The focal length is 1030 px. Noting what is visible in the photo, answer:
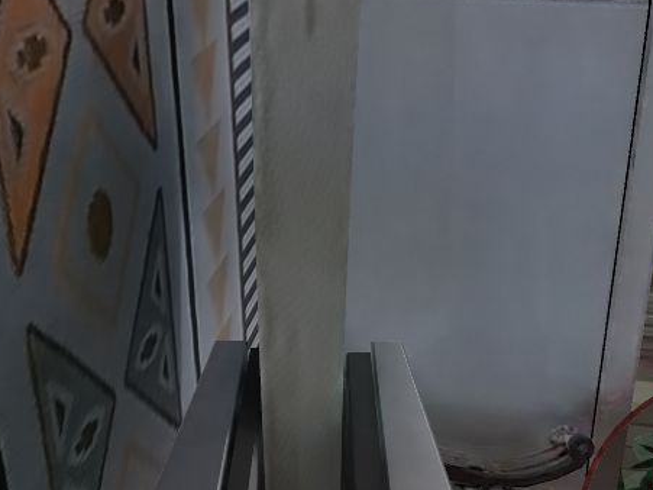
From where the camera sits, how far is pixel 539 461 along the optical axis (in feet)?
2.372

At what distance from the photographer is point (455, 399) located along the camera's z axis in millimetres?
712

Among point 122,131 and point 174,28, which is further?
point 174,28

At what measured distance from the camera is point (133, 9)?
279 mm

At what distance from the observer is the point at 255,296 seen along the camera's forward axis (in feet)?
1.460

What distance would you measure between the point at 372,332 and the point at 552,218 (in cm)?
14.6

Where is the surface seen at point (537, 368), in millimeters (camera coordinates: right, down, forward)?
(141, 82, 690)

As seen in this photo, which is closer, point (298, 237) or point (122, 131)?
point (298, 237)

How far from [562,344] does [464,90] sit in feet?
0.604

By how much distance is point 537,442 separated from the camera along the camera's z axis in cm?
71.6

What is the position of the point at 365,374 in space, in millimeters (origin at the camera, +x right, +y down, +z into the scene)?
(5, 15, 123)

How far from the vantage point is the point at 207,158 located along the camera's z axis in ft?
1.175

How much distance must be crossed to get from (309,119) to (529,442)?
647 mm

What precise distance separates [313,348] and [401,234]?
0.555m

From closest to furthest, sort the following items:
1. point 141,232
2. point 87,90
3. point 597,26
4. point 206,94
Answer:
point 87,90
point 141,232
point 206,94
point 597,26

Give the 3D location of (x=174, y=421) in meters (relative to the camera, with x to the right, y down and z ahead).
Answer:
(-0.050, 0.058, 0.343)

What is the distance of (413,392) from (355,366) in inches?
0.41

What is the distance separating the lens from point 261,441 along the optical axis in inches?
4.65

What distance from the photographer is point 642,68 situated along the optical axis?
23.91 inches

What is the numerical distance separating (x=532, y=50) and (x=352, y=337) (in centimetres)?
22.9

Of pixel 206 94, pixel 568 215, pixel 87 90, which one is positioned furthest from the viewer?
pixel 568 215

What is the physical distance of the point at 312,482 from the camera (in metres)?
0.116

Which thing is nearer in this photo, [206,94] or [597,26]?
[206,94]
